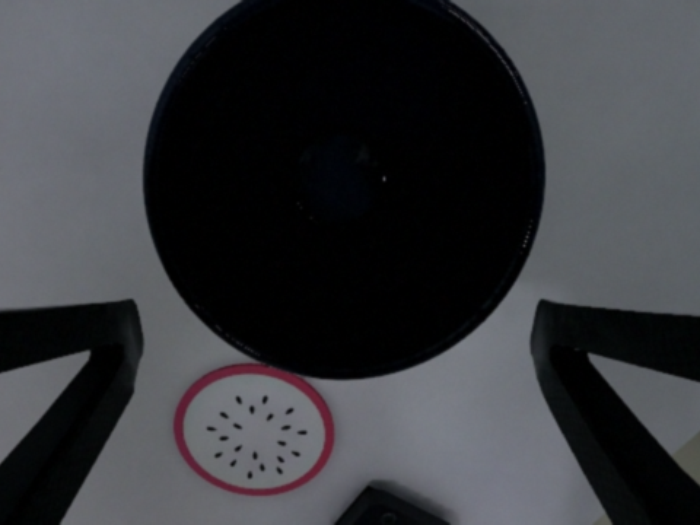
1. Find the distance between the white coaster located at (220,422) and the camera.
approx. 20.8 centimeters
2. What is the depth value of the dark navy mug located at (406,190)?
approx. 14.7 centimeters
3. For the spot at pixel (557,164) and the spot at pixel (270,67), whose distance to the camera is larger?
the spot at pixel (557,164)
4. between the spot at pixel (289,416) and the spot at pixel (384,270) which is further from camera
the spot at pixel (289,416)
